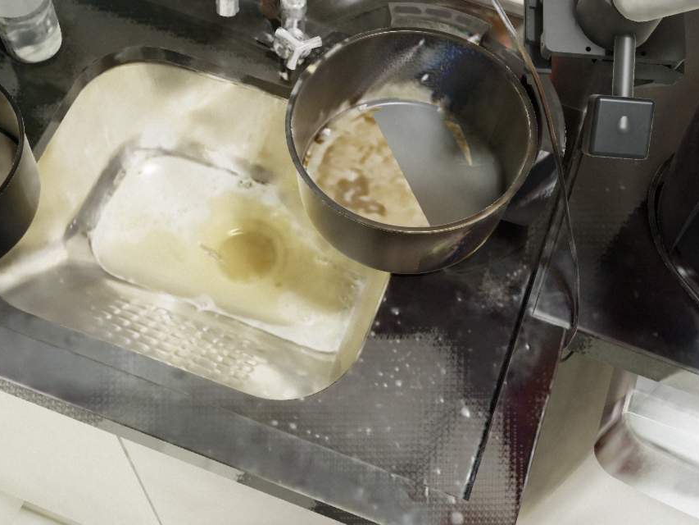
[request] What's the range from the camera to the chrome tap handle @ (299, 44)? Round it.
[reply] Its depth is about 91 centimetres.
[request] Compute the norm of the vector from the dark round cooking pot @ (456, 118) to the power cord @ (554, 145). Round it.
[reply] Best guess: 24 centimetres.
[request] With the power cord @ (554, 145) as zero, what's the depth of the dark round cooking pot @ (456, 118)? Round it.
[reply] Around 22 centimetres, I think.
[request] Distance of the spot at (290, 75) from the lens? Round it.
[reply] I'd say 97 centimetres.
